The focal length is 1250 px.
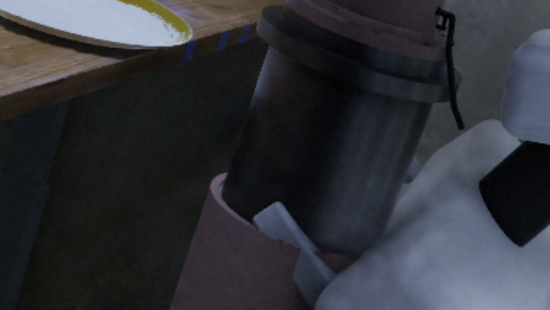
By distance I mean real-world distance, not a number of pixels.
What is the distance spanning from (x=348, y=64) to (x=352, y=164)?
82mm

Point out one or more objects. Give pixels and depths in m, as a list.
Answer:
- white plate (89, 22): 1.235 m

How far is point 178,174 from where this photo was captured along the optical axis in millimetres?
2050

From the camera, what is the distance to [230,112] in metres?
2.00

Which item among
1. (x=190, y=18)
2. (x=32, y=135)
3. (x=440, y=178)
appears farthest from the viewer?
(x=32, y=135)

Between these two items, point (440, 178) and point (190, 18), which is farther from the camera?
point (190, 18)

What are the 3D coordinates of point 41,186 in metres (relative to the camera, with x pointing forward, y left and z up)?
(2.084, 0.388, -0.052)

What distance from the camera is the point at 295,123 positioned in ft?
3.05

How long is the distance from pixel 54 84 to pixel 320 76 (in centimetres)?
25.0

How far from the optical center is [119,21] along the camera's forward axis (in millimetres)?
1279

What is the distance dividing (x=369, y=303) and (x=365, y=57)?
177mm

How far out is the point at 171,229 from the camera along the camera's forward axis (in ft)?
6.80

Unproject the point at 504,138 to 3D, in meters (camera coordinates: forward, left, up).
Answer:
(1.295, -0.239, 0.017)

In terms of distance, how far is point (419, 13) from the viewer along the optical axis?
0.92 m

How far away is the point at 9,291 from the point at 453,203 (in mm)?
1267

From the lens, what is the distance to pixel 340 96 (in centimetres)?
91.5

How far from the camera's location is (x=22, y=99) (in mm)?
996
